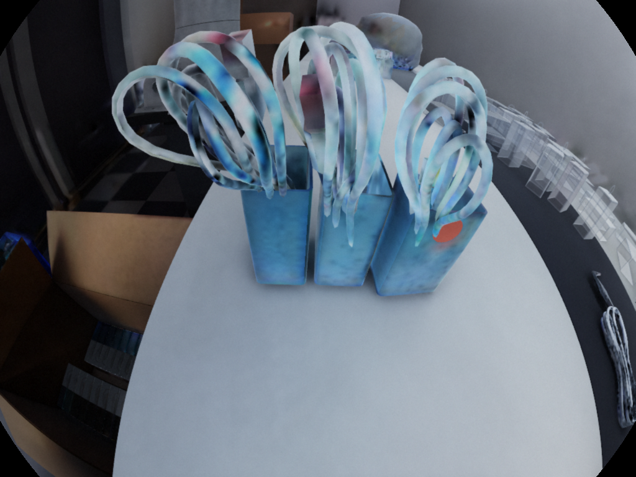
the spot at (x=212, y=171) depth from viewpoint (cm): 6.5
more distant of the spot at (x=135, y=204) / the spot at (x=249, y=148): spot at (x=135, y=204)
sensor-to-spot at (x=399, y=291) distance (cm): 14.3
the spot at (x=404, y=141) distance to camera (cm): 6.3
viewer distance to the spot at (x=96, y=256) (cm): 37.9
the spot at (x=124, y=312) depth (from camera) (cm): 45.2
